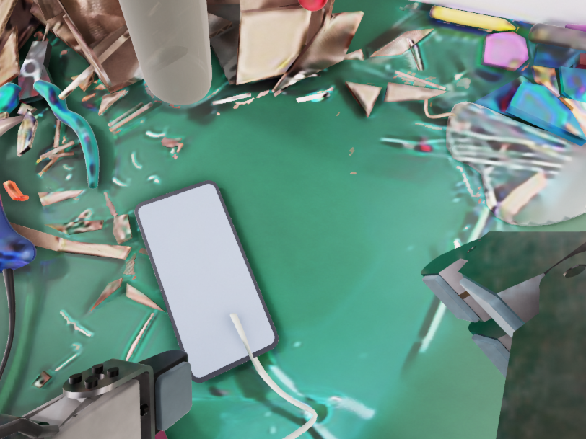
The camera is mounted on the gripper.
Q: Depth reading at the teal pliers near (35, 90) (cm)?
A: 28.3 centimeters.
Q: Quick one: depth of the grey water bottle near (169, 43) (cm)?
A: 24.4 centimeters.
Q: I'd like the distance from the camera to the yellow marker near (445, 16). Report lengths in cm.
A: 38.9 centimeters.
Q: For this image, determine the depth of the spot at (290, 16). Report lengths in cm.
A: 27.1 centimeters.
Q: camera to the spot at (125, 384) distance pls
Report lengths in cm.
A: 11.3 centimeters.
